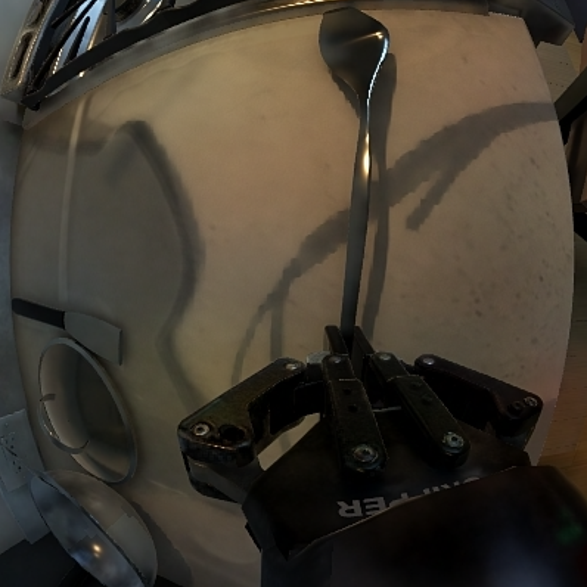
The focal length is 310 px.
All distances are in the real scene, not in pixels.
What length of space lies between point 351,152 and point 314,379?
14.7 cm

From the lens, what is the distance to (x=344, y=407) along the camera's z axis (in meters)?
0.086

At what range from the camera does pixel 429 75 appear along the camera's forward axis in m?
0.166

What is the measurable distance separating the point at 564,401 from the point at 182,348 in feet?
4.687

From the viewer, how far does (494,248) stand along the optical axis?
0.168 meters

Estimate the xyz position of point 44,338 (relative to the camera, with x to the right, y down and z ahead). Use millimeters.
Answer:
(-306, 58, 294)

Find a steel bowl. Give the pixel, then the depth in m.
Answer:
(77, 527), 0.275 m

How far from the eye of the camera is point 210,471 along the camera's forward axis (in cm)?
7.6

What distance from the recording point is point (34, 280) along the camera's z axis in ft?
0.958

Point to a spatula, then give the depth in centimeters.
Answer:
[90,335], 25.5 centimeters

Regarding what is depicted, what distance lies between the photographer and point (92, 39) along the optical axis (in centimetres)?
28.2

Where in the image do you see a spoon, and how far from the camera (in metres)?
(344, 28), 0.154 metres

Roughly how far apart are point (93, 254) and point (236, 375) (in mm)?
183

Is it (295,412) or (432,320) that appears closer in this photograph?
(295,412)

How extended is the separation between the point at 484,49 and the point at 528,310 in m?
0.196

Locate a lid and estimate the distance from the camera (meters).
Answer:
(80, 404), 0.253 meters

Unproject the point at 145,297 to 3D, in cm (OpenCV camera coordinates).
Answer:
(-12.4, 0.4, 24.0)

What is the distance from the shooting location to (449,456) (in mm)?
65

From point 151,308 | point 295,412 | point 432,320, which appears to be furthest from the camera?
point 151,308

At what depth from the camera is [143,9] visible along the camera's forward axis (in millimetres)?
245

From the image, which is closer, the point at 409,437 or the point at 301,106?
the point at 409,437
